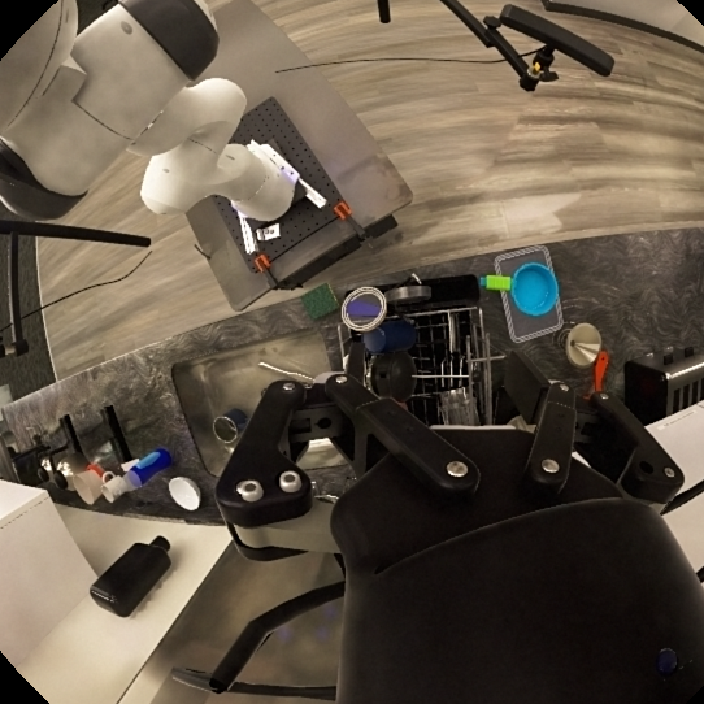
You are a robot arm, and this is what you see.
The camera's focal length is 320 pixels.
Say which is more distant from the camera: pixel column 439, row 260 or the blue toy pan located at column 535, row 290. pixel column 439, row 260
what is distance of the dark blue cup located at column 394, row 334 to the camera about 618 mm
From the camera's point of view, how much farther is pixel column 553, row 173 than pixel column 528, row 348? about 559 mm
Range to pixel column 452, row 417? about 602 mm
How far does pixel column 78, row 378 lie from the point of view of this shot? about 1022 mm
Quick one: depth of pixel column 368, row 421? about 92 mm
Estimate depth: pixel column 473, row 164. about 1370 mm
